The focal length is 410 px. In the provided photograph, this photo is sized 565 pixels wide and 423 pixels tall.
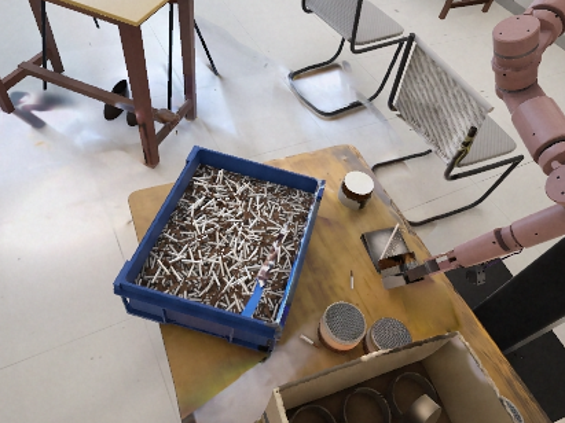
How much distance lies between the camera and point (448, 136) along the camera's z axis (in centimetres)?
156.6

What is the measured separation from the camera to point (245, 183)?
0.90m

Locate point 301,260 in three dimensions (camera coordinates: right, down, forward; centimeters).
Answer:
(3.7, 9.4, 79.1)

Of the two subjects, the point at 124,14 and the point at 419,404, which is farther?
the point at 124,14

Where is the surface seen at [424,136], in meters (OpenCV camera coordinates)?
(0.601, -0.319, 1.729)

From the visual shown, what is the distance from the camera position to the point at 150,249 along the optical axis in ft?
2.56

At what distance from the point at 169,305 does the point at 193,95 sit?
1620mm

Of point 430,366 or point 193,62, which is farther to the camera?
point 193,62

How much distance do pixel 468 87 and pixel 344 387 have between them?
3.636 ft

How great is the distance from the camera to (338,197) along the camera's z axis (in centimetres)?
102.3

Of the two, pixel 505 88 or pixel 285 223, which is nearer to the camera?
pixel 505 88

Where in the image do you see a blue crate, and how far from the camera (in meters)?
(201, 315), 0.701 meters

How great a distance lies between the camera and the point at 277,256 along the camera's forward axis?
0.80 metres

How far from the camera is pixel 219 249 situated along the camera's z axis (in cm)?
79.5

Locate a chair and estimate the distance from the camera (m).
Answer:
[448, 120], 1.528 m

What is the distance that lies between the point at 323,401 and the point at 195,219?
419 mm

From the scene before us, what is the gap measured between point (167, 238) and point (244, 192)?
0.623 feet

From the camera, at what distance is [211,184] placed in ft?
2.91

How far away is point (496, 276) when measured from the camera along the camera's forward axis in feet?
4.97
